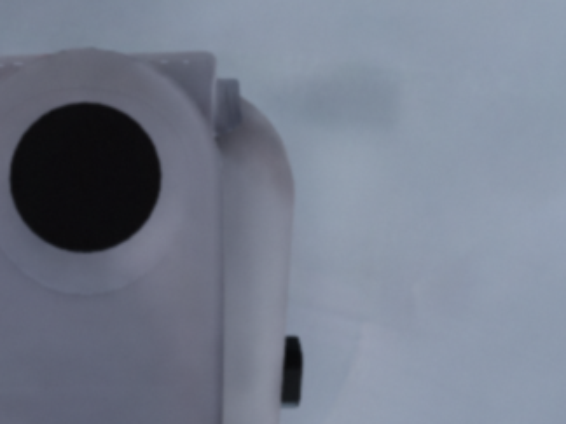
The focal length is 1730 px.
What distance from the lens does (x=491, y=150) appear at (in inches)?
8.25

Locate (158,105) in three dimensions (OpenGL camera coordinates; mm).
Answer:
(-9, 7, -120)

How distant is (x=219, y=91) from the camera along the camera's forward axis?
14.7cm

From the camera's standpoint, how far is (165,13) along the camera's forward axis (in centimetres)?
19.9

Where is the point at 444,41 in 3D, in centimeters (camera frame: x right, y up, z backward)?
(1.8, 1.9, -20.3)

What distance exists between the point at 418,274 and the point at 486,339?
0.013 m

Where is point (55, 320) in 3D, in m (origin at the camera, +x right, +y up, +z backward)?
(-0.015, -0.007, -0.117)

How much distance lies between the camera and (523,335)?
221 mm

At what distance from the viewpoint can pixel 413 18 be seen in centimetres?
20.1

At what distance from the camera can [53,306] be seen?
117 millimetres

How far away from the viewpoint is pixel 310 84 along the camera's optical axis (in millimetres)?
204

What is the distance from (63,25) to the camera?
0.650ft

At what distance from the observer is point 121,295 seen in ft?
0.386
